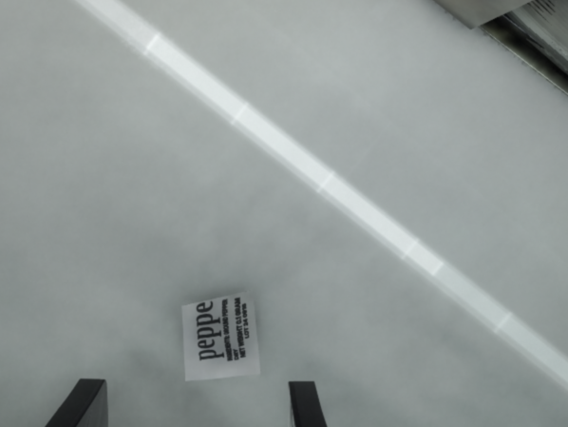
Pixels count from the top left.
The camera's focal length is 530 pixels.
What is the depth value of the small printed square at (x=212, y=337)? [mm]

177 mm

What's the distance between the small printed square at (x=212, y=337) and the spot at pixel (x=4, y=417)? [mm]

80 mm

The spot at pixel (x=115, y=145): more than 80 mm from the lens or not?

yes

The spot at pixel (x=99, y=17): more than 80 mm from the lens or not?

yes

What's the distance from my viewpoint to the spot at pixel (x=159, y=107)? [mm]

170 mm

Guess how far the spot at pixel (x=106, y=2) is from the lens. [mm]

165 mm

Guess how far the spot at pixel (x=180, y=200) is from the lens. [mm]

175 mm

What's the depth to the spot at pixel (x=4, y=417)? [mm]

182 mm

